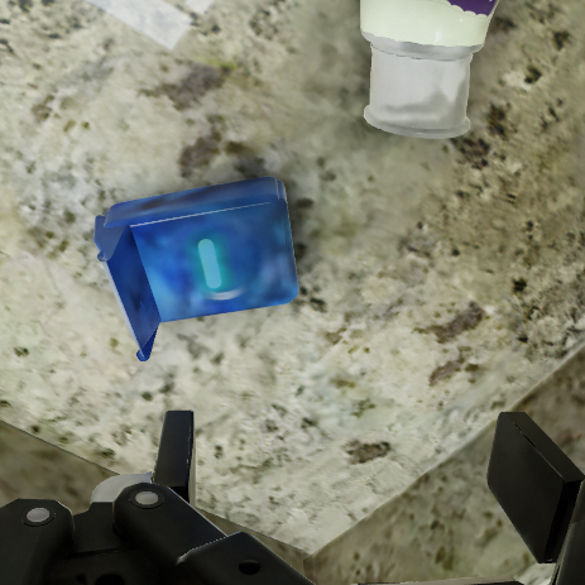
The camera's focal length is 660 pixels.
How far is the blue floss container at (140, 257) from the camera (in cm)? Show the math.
Physical size ≈ 5.9 cm
Edges: (112, 289), (289, 219)
Apparent size = √((289 - 112)² + (289 - 219)²) = 190 px
Depth = focal length × physical size / apparent size = 660 × 5.9 / 190 = 20.5 cm
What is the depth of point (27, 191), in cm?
21.0
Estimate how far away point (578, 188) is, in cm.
20.4
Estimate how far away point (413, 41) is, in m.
0.14
